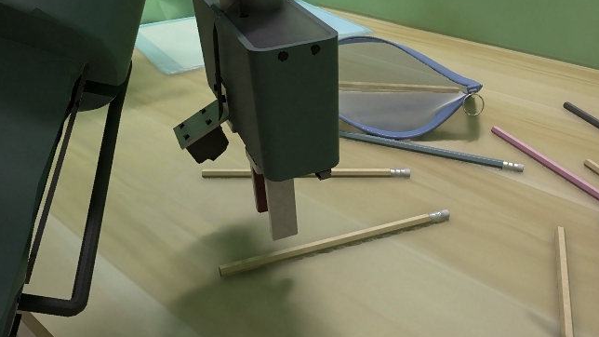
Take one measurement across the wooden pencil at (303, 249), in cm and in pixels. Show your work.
True size ≈ 18.7 cm
Edge pixels: (219, 271), (449, 213)
Apparent size = √((449 − 219)² + (271 − 213)²) = 237 px
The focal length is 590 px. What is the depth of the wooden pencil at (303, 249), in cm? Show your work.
Depth = focal length × true size / apparent size = 590 × 18.7 / 237 = 46.6 cm
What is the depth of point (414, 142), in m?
0.590
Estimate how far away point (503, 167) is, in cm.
54.0
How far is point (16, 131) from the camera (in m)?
0.162
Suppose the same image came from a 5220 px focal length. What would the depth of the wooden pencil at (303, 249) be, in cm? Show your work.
Depth = focal length × true size / apparent size = 5220 × 18.7 / 237 = 411.9 cm
